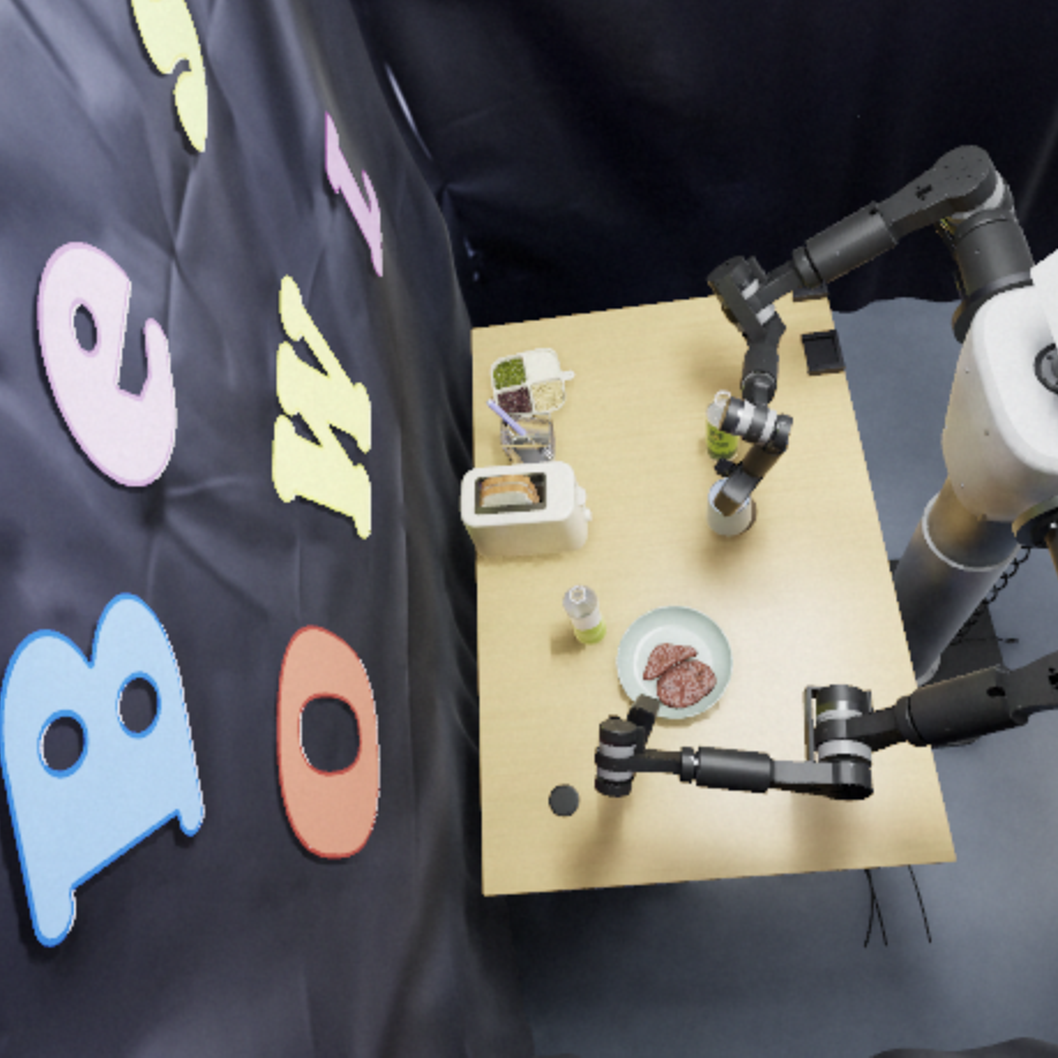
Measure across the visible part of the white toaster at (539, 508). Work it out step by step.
Real span ~ 24.0 cm
Edges: (461, 514), (585, 505)
Span in the image = sqrt((585 - 461)**2 + (514 - 505)**2) = 124 px
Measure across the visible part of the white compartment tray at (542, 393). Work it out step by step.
Real span ~ 16.7 cm
Edges: (490, 380), (564, 380)
Span in the image = 564 - 490 = 74 px
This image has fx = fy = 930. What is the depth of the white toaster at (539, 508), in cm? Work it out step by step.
Distance = focal length * real span / span in the image = 930 * 24.0 / 124 = 180.0 cm
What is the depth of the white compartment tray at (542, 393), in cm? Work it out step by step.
Distance = focal length * real span / span in the image = 930 * 16.7 / 74 = 209.9 cm
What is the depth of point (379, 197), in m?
1.998
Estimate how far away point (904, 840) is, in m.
1.593
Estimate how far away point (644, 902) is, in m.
2.305
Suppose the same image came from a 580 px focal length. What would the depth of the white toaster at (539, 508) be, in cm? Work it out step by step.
Distance = focal length * real span / span in the image = 580 * 24.0 / 124 = 112.3 cm
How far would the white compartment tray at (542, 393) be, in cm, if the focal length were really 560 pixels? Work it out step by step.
Distance = focal length * real span / span in the image = 560 * 16.7 / 74 = 126.4 cm
